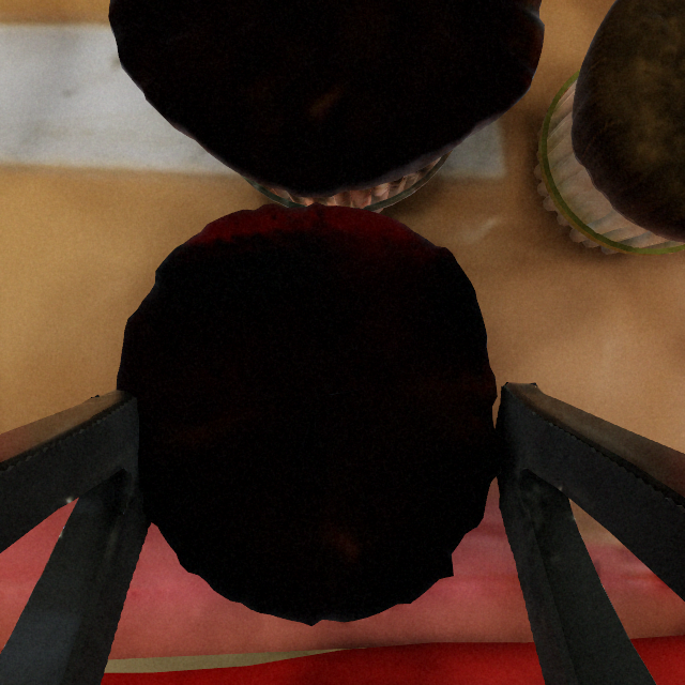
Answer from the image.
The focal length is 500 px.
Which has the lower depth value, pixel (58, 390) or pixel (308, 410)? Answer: Pixel (308, 410).
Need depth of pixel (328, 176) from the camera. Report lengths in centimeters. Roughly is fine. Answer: 8 cm.
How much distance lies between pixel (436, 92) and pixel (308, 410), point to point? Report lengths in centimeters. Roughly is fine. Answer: 5 cm.
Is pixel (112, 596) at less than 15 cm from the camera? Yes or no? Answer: Yes.
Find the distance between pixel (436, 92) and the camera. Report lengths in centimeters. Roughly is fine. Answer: 8 cm.
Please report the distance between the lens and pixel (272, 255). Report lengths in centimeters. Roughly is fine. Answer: 7 cm.
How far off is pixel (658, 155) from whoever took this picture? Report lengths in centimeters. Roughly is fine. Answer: 8 cm.
